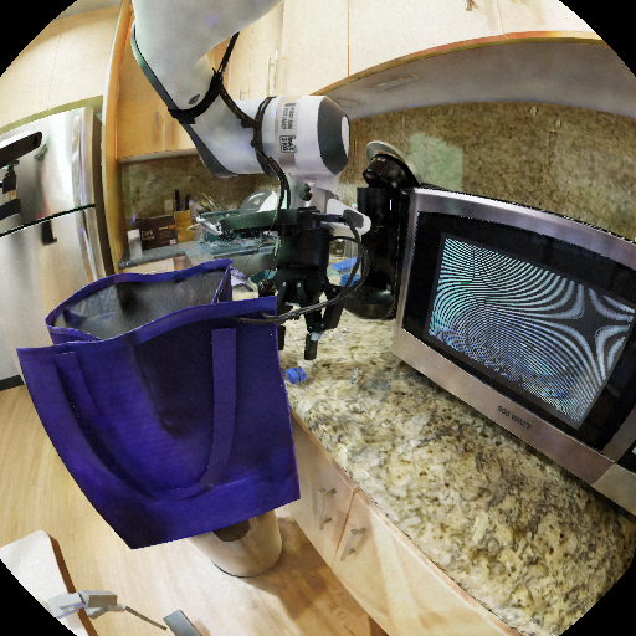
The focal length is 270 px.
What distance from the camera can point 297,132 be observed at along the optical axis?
23.0 centimetres

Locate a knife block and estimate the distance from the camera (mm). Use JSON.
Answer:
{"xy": [183, 222], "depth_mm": 1459}

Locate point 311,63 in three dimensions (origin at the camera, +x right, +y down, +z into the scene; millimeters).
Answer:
(-20, -739, 558)

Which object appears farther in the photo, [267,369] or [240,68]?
[240,68]

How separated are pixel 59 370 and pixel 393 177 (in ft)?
1.978

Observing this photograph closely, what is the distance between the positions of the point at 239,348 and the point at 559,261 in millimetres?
349

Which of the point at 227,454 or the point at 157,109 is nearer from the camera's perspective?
the point at 227,454

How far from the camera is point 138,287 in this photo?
0.401 m

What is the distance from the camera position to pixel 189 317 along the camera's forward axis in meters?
0.243

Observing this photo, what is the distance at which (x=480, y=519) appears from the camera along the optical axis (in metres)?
0.198

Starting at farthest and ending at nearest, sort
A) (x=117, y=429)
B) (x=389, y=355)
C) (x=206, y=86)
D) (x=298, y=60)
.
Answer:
1. (x=298, y=60)
2. (x=389, y=355)
3. (x=117, y=429)
4. (x=206, y=86)

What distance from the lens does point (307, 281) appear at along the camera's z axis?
355 mm

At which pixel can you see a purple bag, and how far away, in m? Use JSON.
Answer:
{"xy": [165, 435], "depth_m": 0.258}

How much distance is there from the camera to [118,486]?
0.242 meters

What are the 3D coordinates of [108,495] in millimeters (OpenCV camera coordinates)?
(-282, 238, 238)

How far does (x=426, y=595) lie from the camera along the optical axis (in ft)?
0.769

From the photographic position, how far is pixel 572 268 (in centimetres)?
18.5

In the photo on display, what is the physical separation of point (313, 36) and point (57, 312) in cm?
93.5

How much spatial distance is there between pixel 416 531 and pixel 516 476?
14.9 cm
